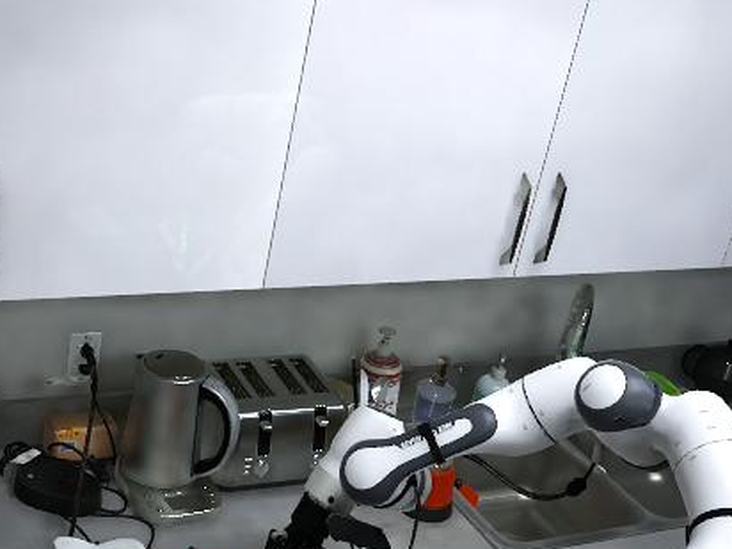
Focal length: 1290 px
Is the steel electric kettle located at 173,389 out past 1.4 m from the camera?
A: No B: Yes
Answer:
B
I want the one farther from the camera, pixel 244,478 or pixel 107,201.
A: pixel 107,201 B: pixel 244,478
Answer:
B
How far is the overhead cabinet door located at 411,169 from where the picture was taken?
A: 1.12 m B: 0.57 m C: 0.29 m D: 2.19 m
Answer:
D
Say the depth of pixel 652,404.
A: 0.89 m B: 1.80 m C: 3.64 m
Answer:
B
